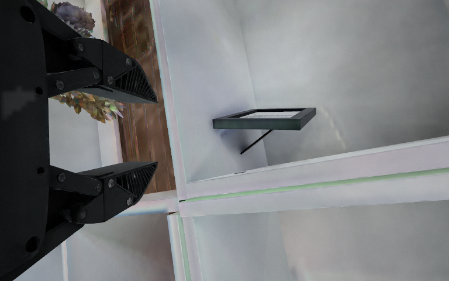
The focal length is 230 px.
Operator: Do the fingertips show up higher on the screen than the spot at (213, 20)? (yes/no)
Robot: No.
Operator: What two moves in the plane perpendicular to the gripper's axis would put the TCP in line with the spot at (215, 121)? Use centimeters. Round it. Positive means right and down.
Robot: 4, -2
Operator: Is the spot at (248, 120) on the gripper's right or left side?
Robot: right
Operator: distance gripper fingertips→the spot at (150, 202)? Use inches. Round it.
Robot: 4
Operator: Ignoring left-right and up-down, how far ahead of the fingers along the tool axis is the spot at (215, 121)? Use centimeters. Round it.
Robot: 12
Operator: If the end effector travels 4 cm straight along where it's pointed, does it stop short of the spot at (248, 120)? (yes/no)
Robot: Yes.
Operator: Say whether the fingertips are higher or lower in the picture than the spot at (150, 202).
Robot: Higher.
